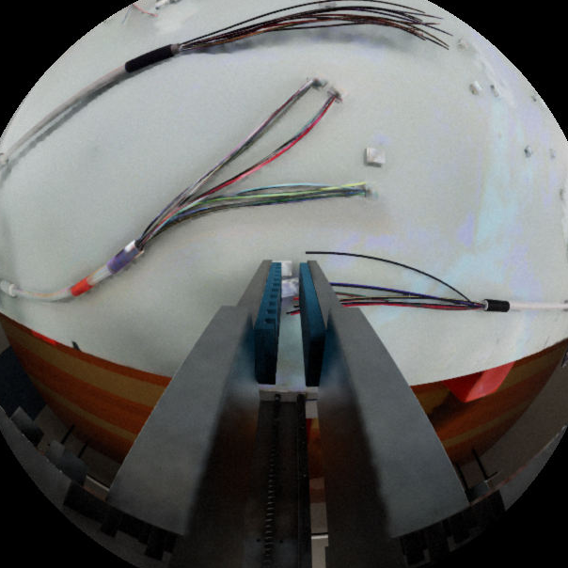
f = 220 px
range to the spot at pixel column 272, row 286 = 62 mm
the spot at pixel column 129, row 257 to the spot at pixel column 219, row 187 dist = 60 mm
range offset the spot at pixel column 311, row 481 behind the spot at pixel column 276, row 119 = 1029 mm
camera range to the spot at pixel column 129, row 257 = 94 mm
the spot at pixel column 295, row 184 observed depth = 86 mm
the spot at pixel column 263, row 270 camera depth = 74 mm
